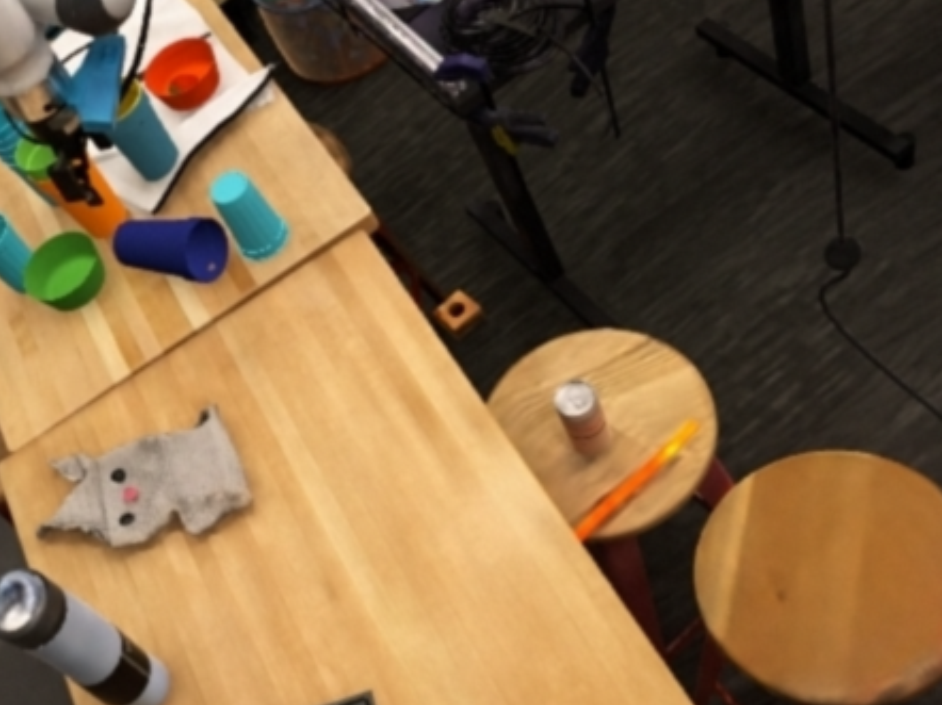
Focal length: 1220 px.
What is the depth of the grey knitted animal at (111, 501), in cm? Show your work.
Physical size ≈ 28.1 cm
Edges: (36, 528), (238, 457)
Size in pixels = √((238 − 36)² + (528 − 457)²) = 214 px
Distance from the camera = focal length × physical size / size in pixels = 1220 × 28.1 / 214 = 160.2 cm
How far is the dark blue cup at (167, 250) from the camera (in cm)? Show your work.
Physical size ≈ 16.2 cm
Edges: (112, 250), (227, 250)
Size in pixels = 227 − 112 = 115 px
Distance from the camera = focal length × physical size / size in pixels = 1220 × 16.2 / 115 = 171.9 cm
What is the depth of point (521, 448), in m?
1.727
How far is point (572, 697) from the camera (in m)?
1.218
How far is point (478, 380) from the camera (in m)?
2.664
